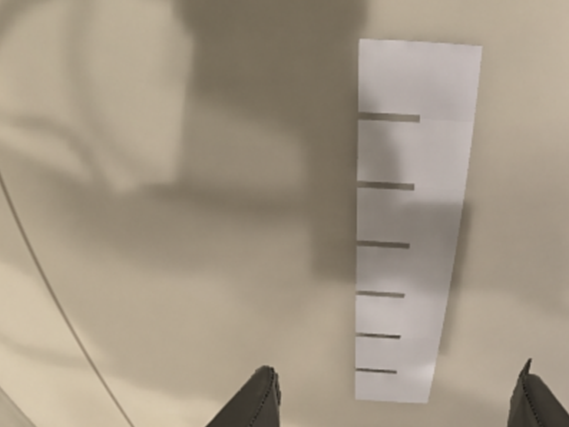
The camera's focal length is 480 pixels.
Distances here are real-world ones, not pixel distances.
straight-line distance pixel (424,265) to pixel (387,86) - 56 mm
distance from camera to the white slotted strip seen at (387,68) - 108 mm
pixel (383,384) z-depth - 173 mm
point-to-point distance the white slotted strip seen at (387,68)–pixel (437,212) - 43 mm
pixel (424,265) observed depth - 138 mm
